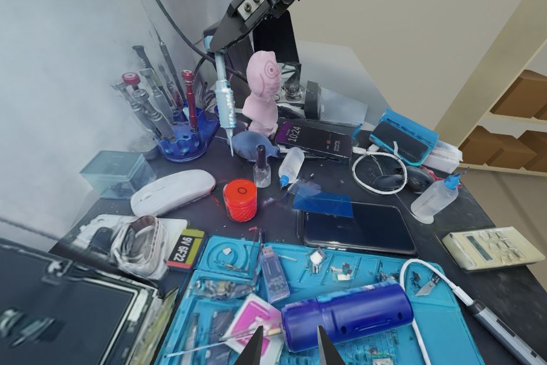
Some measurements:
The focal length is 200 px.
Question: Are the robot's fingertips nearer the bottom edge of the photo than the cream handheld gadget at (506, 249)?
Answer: Yes.

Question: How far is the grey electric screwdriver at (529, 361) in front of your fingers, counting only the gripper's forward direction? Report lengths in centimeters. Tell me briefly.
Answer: 8.5 centimeters in the pointing direction.

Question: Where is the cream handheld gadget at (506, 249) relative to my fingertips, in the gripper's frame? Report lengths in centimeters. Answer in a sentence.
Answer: The TCP reaches the cream handheld gadget at (506, 249) after a tool-frame translation of 28.1 centimeters right, 2.5 centimeters down and 16.4 centimeters forward.

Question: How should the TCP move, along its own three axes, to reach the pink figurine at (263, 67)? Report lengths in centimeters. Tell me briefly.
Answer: Estimate: 4.8 centimeters left, 25.6 centimeters up and 26.7 centimeters forward.

